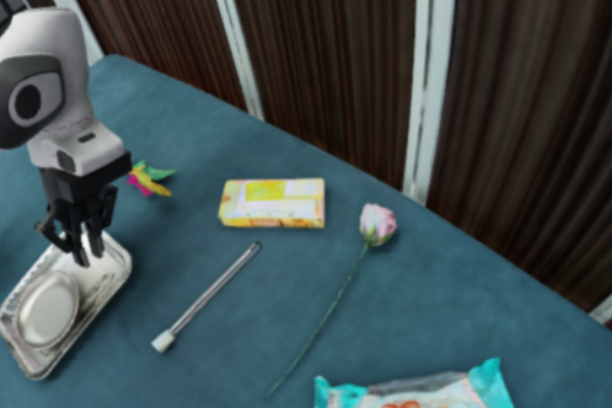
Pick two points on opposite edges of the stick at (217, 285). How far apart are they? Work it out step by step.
Real size ≈ 16.8 cm
Edge pixels: (170, 333), (261, 243)
Size in the image = sqrt((261 - 170)^2 + (333 - 243)^2) = 128 px
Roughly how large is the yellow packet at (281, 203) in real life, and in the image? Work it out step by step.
Real size ≈ 14.8 cm
Edge pixels: (221, 203), (324, 203)
Size in the image = 324 - 221 = 103 px
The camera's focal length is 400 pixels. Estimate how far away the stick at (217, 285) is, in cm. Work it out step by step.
Depth = focal length * real size / size in the image = 400 * 16.8 / 128 = 52.5 cm
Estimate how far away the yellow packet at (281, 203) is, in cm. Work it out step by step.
Depth = focal length * real size / size in the image = 400 * 14.8 / 103 = 57.5 cm
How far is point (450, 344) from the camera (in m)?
0.432
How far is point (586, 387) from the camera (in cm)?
36.3
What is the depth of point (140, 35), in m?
0.862
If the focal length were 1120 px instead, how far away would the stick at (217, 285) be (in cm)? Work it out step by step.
Depth = focal length * real size / size in the image = 1120 * 16.8 / 128 = 147.0 cm
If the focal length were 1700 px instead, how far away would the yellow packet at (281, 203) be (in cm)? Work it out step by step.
Depth = focal length * real size / size in the image = 1700 * 14.8 / 103 = 244.3 cm
